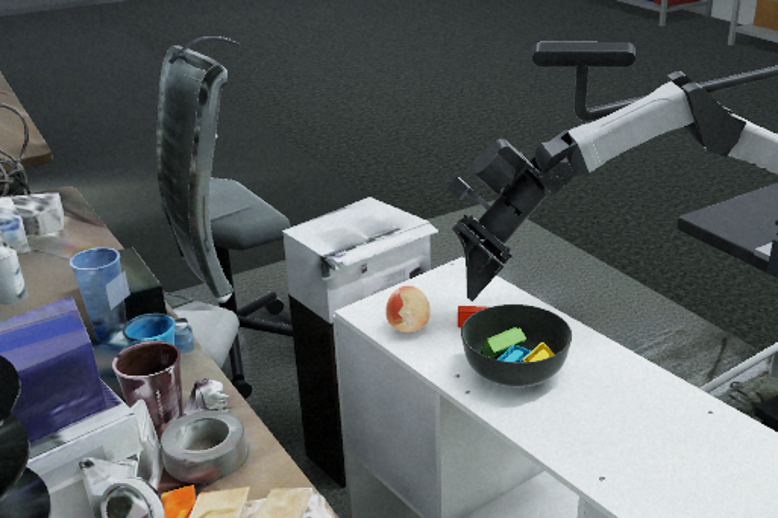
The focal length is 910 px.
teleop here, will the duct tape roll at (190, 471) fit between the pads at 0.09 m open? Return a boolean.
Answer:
false
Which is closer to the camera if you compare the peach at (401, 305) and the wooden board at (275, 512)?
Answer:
the wooden board
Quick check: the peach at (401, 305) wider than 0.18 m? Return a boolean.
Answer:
false
